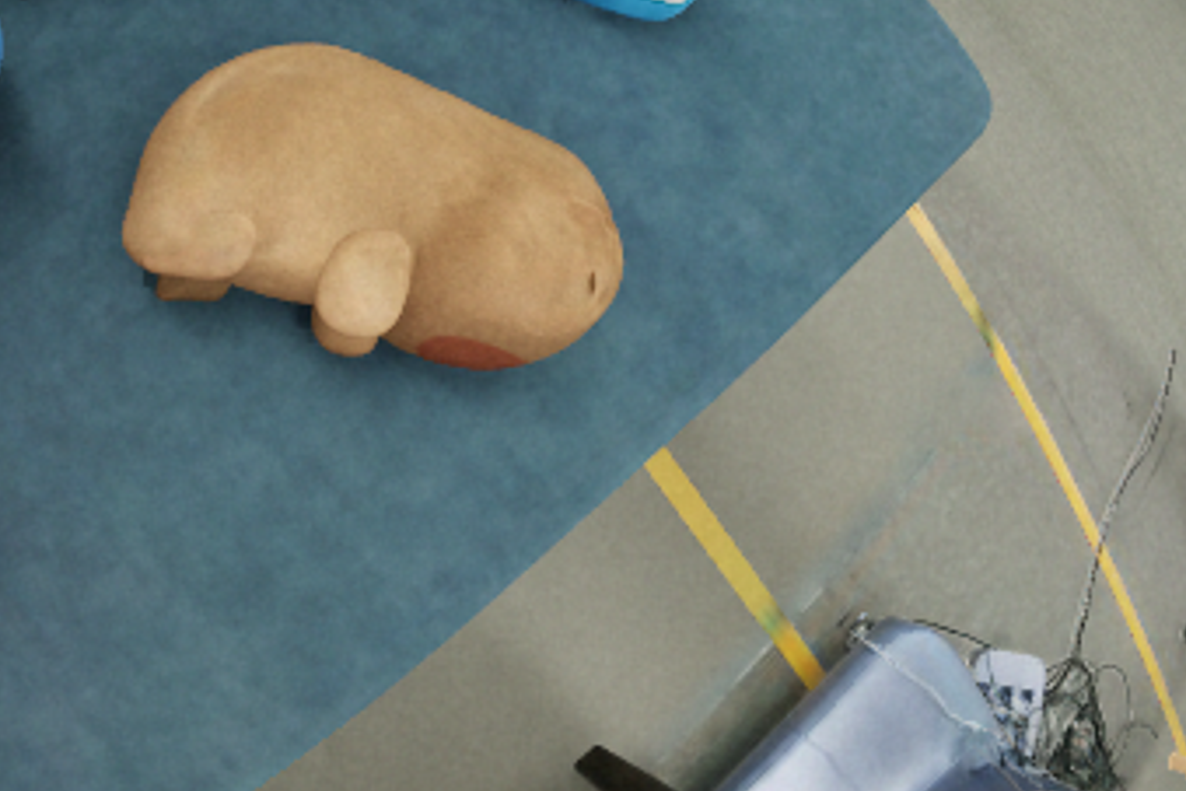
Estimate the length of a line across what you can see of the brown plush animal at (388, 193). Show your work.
Real size ≈ 13.7 cm
Opposite edges: (339, 353), (423, 84)
Size in pixels = √((423 - 339)² + (353 - 84)²) = 282 px
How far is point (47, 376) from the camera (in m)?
0.353
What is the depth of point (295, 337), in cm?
40.0
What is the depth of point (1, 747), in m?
0.297
